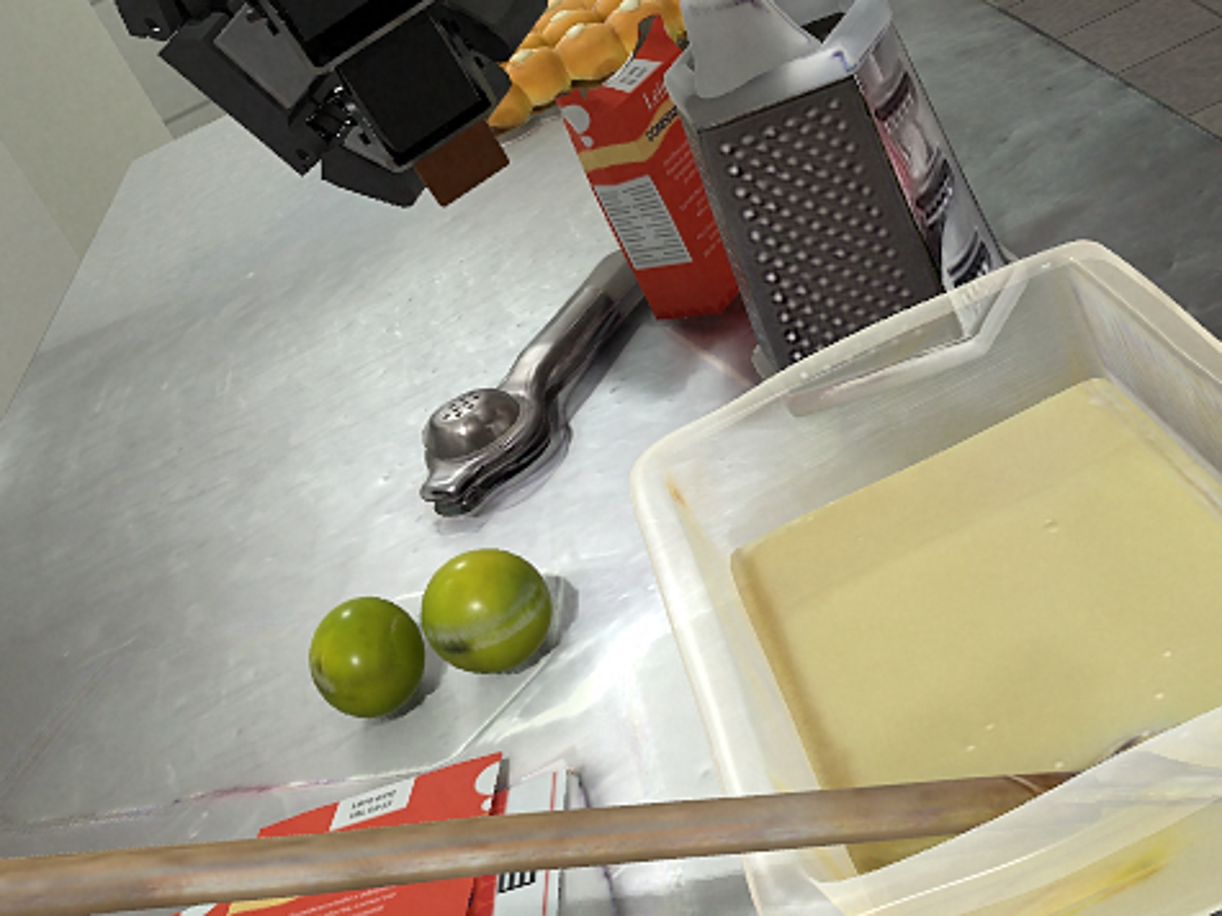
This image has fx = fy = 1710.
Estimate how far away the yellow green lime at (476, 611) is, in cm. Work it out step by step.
True size ~ 5.1 cm
Endpoints: (421, 611), (553, 611)
Size in pixels = 553 - 421 = 132 px
Distance from the camera = focal length * true size / size in pixels = 1710 * 5.1 / 132 = 66.1 cm
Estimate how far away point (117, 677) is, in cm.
82.0
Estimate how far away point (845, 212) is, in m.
0.711
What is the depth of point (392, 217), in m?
1.278
